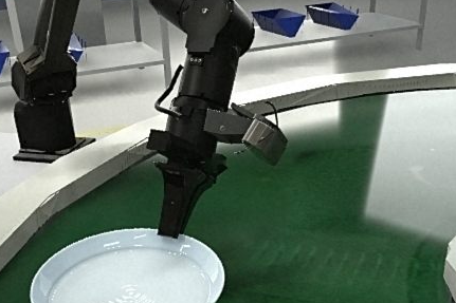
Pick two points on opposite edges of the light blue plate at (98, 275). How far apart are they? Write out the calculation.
Physical span ~ 17.8 cm
Edges: (30, 288), (223, 288)
Span in the image = 223 - 30 = 193 px
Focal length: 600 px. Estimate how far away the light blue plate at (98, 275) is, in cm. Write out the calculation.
Distance from the camera = focal length * physical span / span in the image = 600 * 17.8 / 193 = 55.3 cm
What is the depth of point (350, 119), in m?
1.15
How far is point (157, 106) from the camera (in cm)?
62.4
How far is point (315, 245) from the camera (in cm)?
75.1
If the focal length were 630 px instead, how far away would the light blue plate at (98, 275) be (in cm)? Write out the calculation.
Distance from the camera = focal length * physical span / span in the image = 630 * 17.8 / 193 = 58.1 cm
